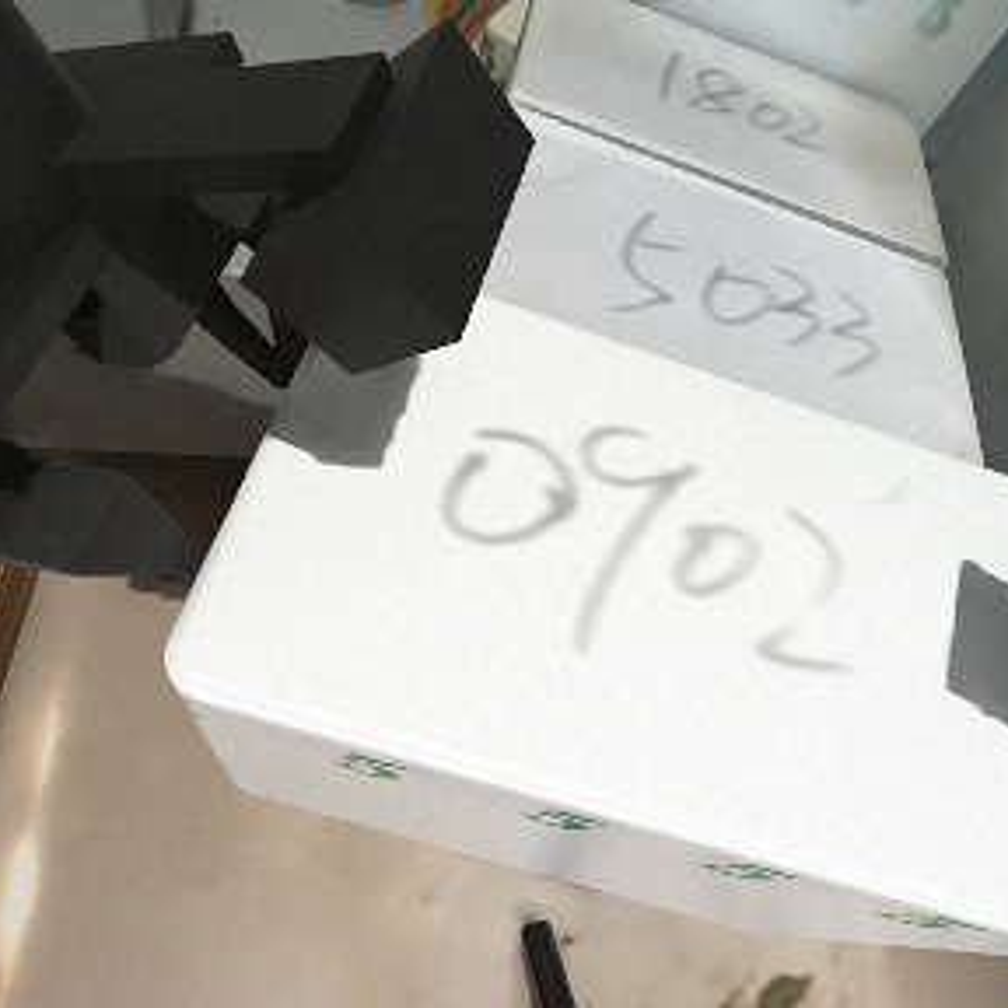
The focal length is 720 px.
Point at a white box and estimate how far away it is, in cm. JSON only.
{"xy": [894, 733], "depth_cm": 18.8}
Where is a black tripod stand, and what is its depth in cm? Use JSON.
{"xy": [547, 971], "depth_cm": 46.5}
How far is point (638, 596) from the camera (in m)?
0.190
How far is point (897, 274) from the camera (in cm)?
36.6
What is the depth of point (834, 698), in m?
0.189
